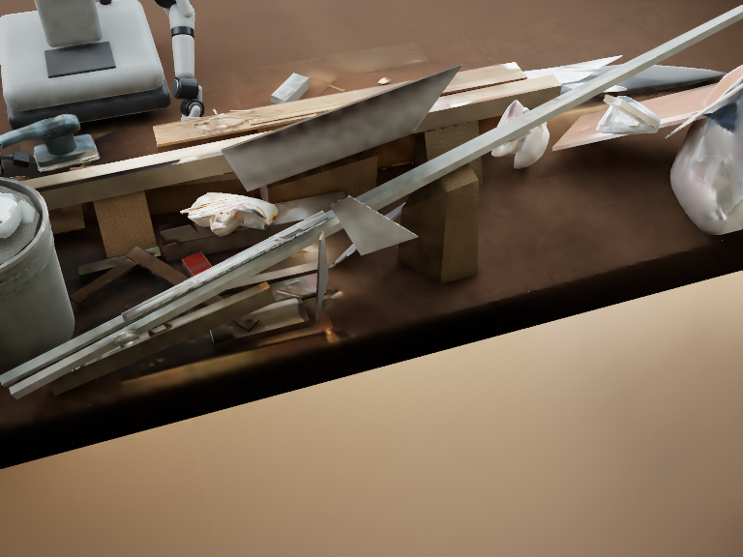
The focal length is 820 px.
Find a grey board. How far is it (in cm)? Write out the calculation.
Pixel: (264, 158)
Opposite edges: (234, 170), (439, 97)
Apparent size = √((439 − 234)² + (170 − 97)²) = 218 px
Real size ≈ 49.4 cm
Depth = focal length × real size / apparent size = 820 × 49.4 / 218 = 185.8 cm
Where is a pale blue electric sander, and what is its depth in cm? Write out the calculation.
Pixel: (52, 158)
Opposite edges: (41, 120), (55, 169)
Apparent size = √((55 − 41)² + (169 − 120)²) = 51 px
Real size ≈ 14.8 cm
Depth = focal length × real size / apparent size = 820 × 14.8 / 51 = 238.0 cm
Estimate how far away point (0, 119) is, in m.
2.628
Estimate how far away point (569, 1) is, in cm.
326.3
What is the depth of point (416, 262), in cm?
221.8
